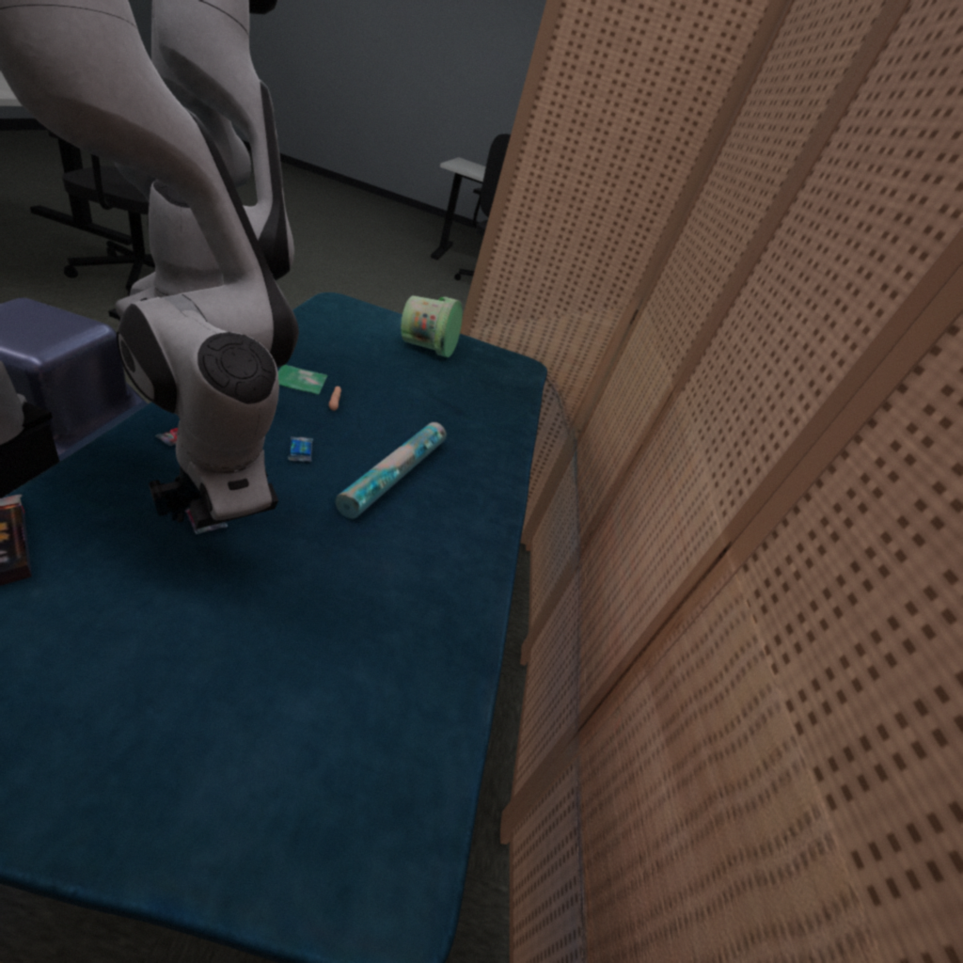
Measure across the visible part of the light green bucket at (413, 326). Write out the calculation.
True size ≈ 12.0 cm
Opposite edges: (420, 345), (430, 299)
Size in pixels = √((430 − 420)² + (345 − 299)²) = 47 px
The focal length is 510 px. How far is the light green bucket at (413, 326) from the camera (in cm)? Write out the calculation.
Depth = focal length × true size ÷ size in pixels = 510 × 12.0 ÷ 47 = 130.2 cm
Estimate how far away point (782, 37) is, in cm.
101.7
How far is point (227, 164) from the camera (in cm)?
97.3
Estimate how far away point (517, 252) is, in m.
1.438
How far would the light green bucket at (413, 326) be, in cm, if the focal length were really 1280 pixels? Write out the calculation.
Depth = focal length × true size ÷ size in pixels = 1280 × 12.0 ÷ 47 = 326.8 cm
